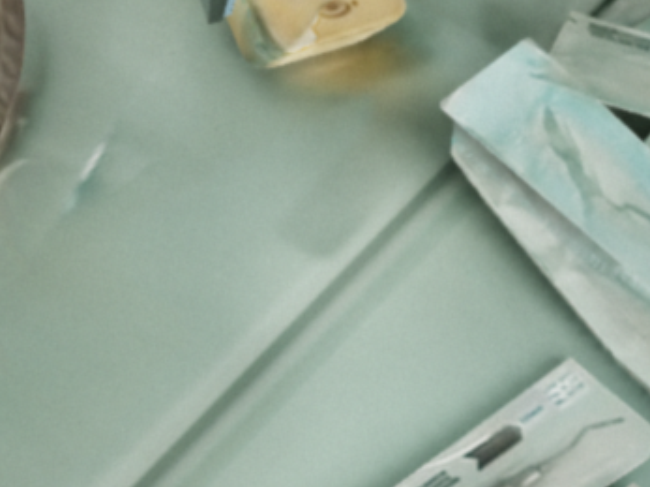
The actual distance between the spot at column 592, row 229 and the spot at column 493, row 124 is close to 5cm.
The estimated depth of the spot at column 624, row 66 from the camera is 91cm.
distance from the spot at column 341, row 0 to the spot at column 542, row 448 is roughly 18cm
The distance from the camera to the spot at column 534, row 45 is 91cm.
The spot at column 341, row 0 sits 94cm from the camera.
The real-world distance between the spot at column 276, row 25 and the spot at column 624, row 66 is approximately 11cm.
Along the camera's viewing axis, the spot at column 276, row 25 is 93cm out.
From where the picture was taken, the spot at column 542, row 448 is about 84cm away.
